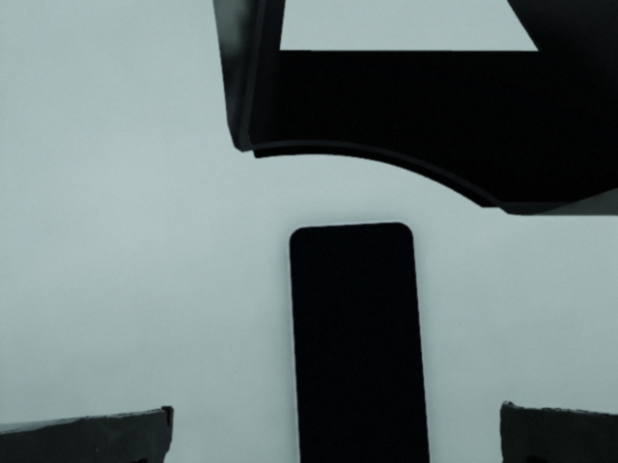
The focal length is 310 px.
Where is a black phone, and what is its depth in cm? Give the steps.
Position in the image: (386, 411)
Opposite edges: (291, 347), (421, 340)
Span in pixels = √((421 - 291)² + (347 - 340)²) = 130 px
Real span ≈ 7.0 cm
Distance from the camera = focal length · real span / span in pixels = 310 · 7.0 / 130 = 16.7 cm
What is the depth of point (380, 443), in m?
0.162
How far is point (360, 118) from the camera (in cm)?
1.8
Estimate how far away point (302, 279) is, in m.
0.168
